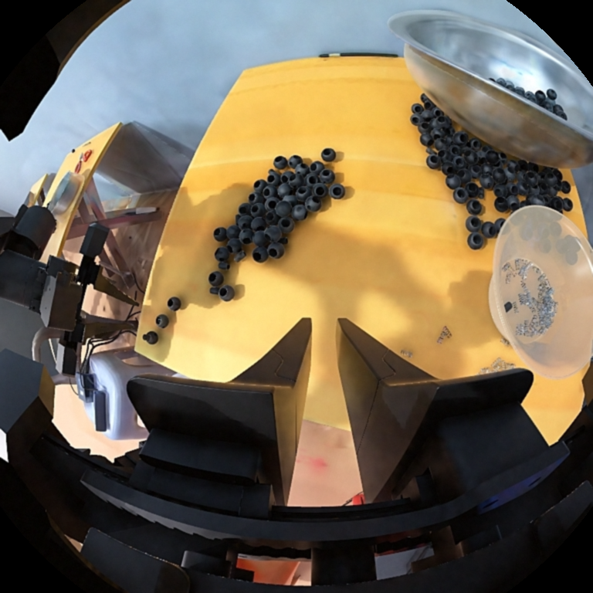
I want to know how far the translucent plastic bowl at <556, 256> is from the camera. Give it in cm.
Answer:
Maybe 14.8 centimeters.
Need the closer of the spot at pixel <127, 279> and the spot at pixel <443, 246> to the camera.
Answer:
The spot at pixel <443, 246> is closest.
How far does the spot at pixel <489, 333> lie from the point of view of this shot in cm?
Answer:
The spot at pixel <489, 333> sits about 19.0 centimeters away.
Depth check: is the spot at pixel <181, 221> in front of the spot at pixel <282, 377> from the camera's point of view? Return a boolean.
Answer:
False
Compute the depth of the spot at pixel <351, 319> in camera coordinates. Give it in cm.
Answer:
The spot at pixel <351, 319> sits about 23.2 centimeters away.
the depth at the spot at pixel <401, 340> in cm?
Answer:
Looks like 21.6 centimeters.
